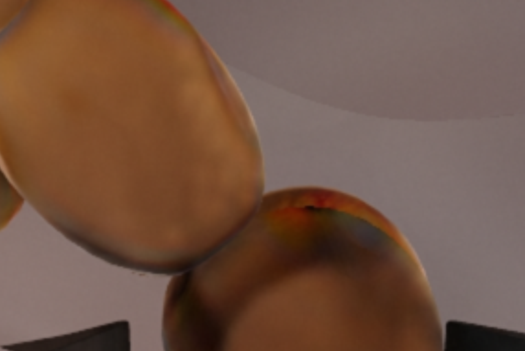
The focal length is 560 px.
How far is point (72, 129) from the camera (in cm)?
10.9
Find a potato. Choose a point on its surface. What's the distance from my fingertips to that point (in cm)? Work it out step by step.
Where the fingertips would meet: at (287, 343), depth ≈ 15.2 cm
Potato: at (188, 149), depth ≈ 11.5 cm
Ahead = object depth - fingertip depth = 11.5 - 15.2 = -3.7 cm
Right of the fingertips ≈ -2.3 cm
Down from the fingertips ≈ -5.3 cm
Straight-line distance = sqrt(ahead^2 + right^2 + down^2) = sqrt((-3.7)^2 + (-2.3)^2 + (-5.3)^2) = 6.9 cm
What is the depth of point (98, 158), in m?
0.111
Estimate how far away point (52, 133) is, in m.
0.110
